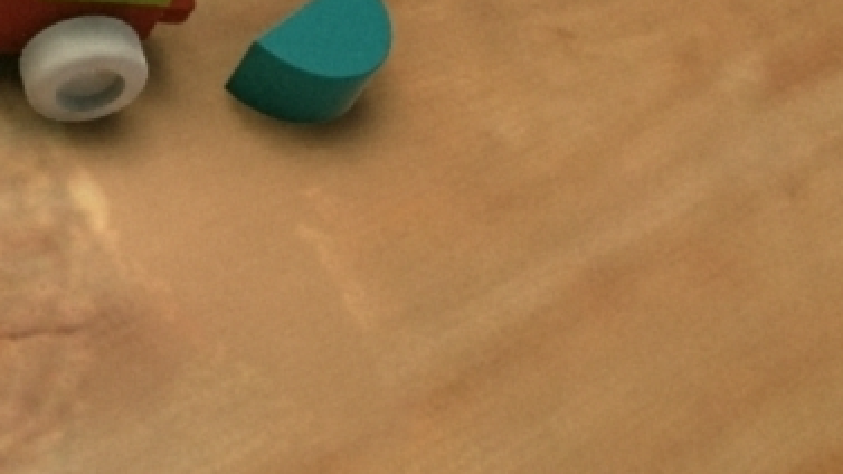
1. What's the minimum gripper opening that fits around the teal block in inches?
approximately 1.1 inches
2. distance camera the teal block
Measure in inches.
approximately 16.1 inches
